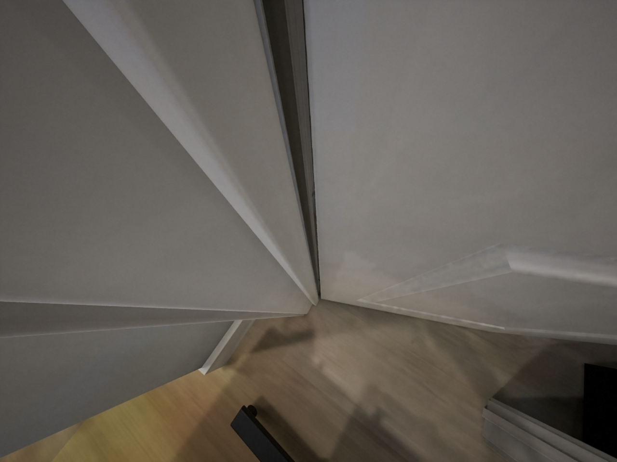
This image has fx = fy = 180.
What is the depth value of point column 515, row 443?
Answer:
~22.5 in
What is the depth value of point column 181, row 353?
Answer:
~20.7 in
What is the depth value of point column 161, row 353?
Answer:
~17.7 in
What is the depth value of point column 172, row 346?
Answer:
~18.7 in
